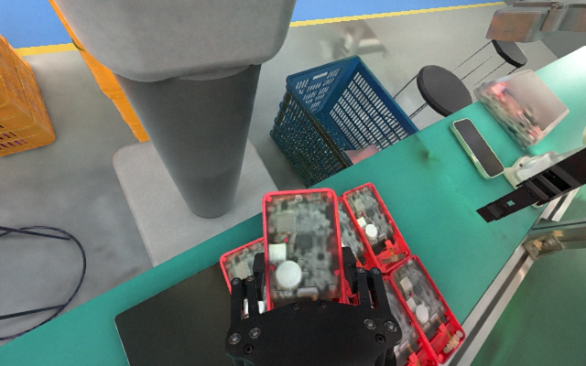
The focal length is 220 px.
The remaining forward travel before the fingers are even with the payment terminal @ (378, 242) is 11.7 centimeters.
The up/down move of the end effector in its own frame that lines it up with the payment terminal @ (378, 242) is 7.0 centimeters down.
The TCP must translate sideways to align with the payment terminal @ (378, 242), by 12.1 centimeters to the right.
